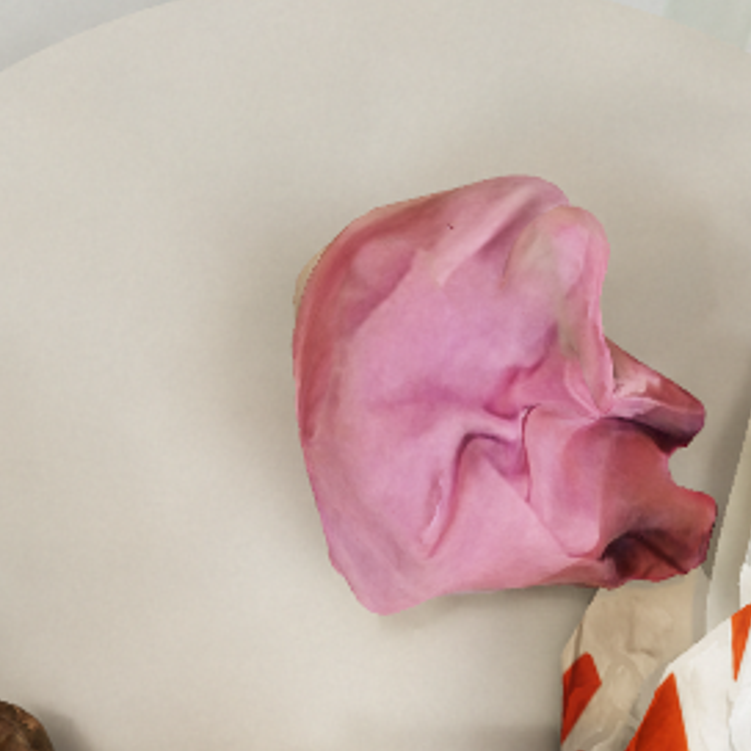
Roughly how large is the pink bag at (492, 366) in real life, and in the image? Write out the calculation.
True size ≈ 14.5 cm
Edges: (462, 185), (529, 584)
Size in the image = sqrt((529 - 462)^2 + (584 - 185)^2) = 405 px
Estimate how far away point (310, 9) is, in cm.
48.4
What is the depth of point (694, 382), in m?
0.353
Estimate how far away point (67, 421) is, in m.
0.311
